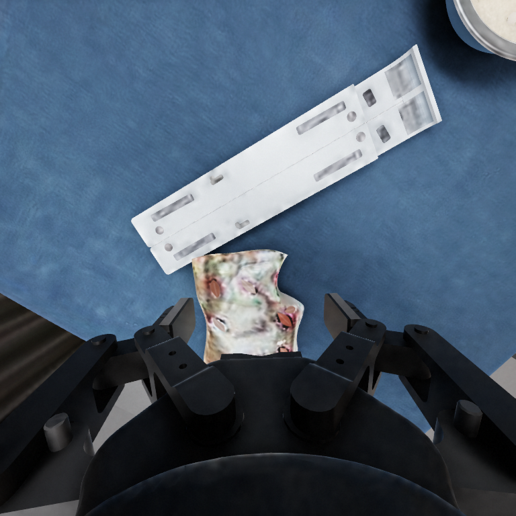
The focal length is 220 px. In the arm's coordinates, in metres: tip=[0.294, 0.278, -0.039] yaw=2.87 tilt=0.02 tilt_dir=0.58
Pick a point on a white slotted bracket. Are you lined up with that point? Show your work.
White slotted bracket: at (242, 190)
Where the gripper would land: (259, 281)
Offset right in the picture ≈ -0.012 m
Offset up in the picture ≈ 0.078 m
Picture right, in the arm's axes = (cos(yaw), sin(yaw)) = (cos(2.87), sin(2.87)) = (-0.963, 0.268)
Picture up, in the arm's axes = (-sin(yaw), cos(yaw)) = (-0.268, -0.963)
Move = offset right × picture right + offset up × picture up = -0.012 × (-0.963, 0.268) + 0.078 × (-0.268, -0.963) = (-0.009, -0.078) m
New position = tip + move = (0.294, 0.278) + (-0.009, -0.078) = (0.285, 0.200) m
Length of the move = √((-0.009)² + (-0.078)²) = 0.079 m
Lined up (within 0.02 m)? 0.079 ≥ 0.02, so no
